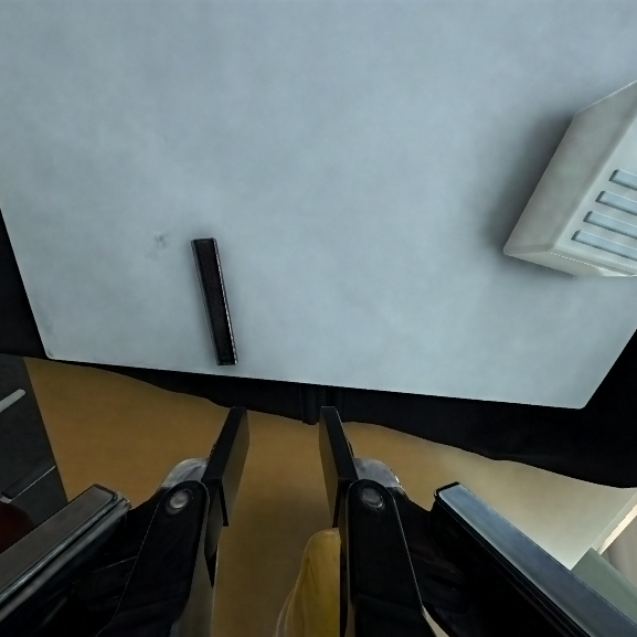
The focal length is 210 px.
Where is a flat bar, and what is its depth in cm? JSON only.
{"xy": [224, 352], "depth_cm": 10.7}
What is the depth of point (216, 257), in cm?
9.3
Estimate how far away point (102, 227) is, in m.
0.092
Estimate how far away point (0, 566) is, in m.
0.038
